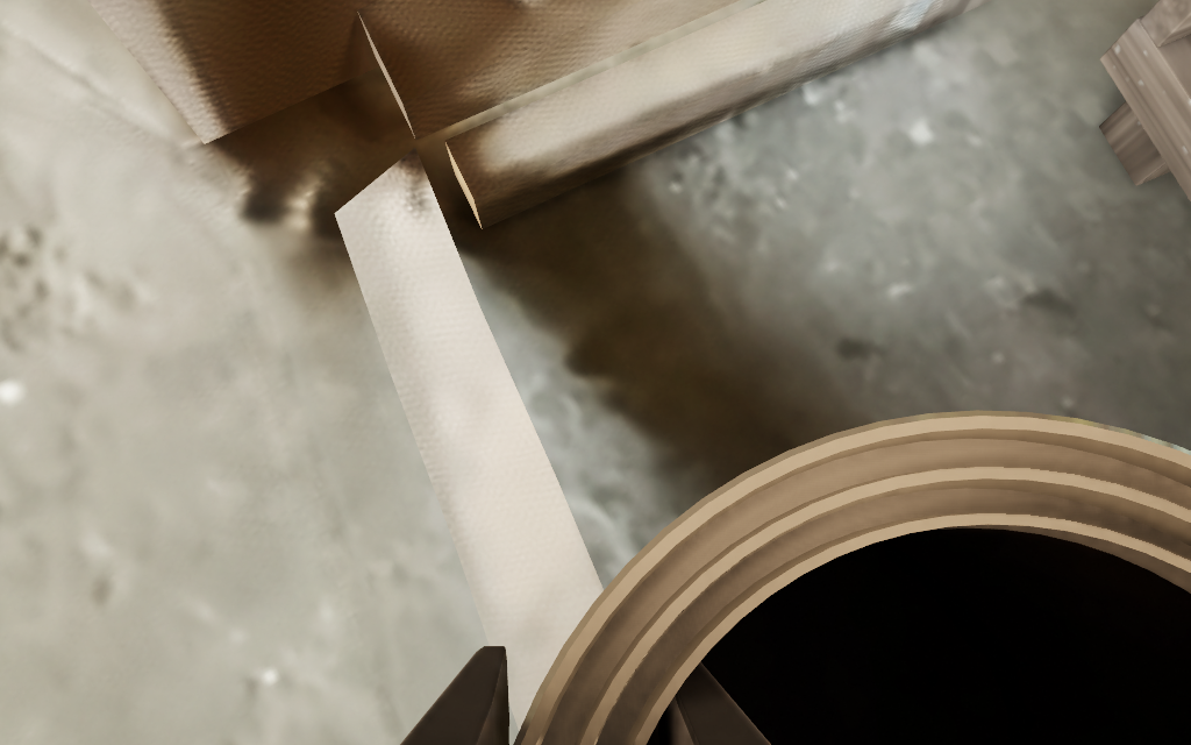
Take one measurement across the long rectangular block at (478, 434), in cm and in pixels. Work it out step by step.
True span ≈ 4.8 cm
Edges: (421, 455), (529, 417)
Apparent span = √((529 − 421)² + (455 − 417)²) = 114 px
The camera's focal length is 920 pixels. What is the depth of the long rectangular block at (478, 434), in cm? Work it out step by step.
Distance = focal length × true span ÷ apparent span = 920 × 4.8 ÷ 114 = 38.7 cm
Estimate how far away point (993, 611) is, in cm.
19.1
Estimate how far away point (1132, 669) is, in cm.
14.8
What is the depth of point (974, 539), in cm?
16.5
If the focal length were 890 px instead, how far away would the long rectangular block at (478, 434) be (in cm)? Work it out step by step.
Distance = focal length × true span ÷ apparent span = 890 × 4.8 ÷ 114 = 37.5 cm
